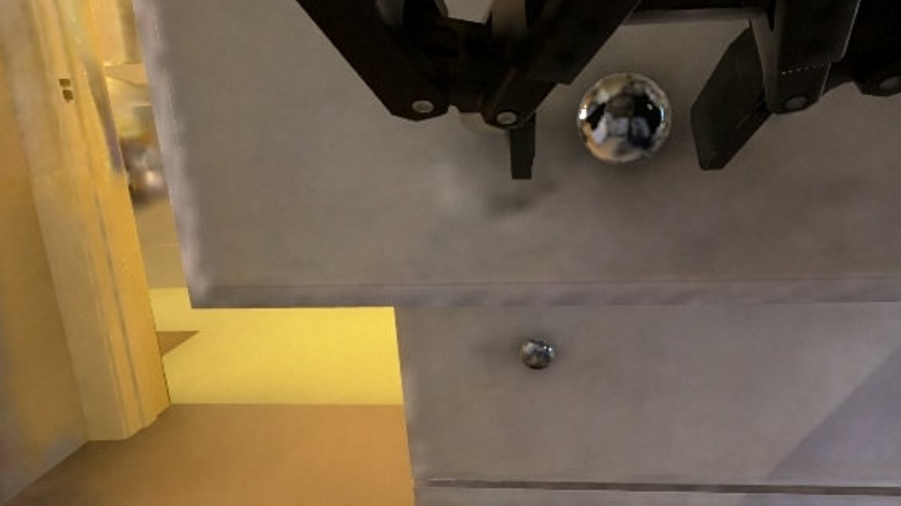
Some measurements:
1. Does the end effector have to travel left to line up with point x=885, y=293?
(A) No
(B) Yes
(A)
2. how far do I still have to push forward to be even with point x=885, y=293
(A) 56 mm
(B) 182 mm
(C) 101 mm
(A)
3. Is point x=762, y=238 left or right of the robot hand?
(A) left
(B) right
(B)
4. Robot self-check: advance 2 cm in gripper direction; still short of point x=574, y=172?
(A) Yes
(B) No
(A)
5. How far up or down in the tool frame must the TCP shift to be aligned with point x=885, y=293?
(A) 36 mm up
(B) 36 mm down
(B)
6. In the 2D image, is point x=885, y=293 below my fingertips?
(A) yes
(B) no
(A)
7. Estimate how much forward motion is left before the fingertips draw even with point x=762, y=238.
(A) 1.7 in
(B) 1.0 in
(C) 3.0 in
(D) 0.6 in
(A)
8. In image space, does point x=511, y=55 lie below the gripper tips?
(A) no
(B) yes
(A)
